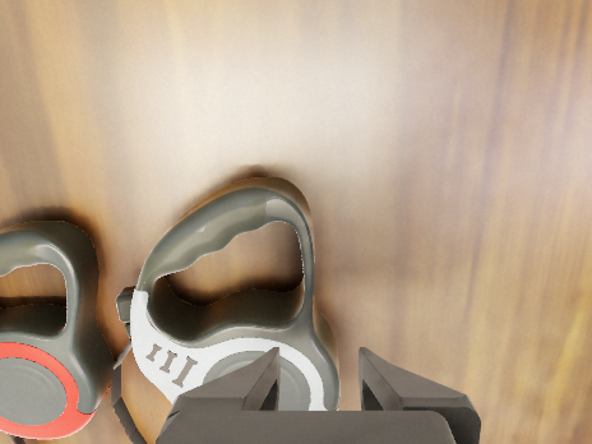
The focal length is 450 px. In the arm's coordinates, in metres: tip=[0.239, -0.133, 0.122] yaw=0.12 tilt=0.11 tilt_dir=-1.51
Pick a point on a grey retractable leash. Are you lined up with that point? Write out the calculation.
Grey retractable leash: at (161, 341)
Going straight down, the gripper lands at: (318, 284)
Error right in the picture ≈ -0.079 m
Error up in the picture ≈ -0.012 m
Picture right, in the arm's axes = (cos(yaw), sin(yaw)) = (cos(0.12), sin(0.12)) = (0.993, 0.120)
Picture up, in the arm's axes = (-sin(yaw), cos(yaw)) = (-0.120, 0.993)
Move = error right × picture right + error up × picture up = -0.079 × (0.993, 0.120) + (-0.012) × (-0.120, 0.993) = (-0.077, -0.021) m
Goal = tip + move = (0.239, -0.133) + (-0.077, -0.021) = (0.162, -0.154) m
Distance to move = √((-0.077)² + (-0.021)²) = 0.080 m
Lined up (within 0.02 m)? 0.080 ≥ 0.02, so no
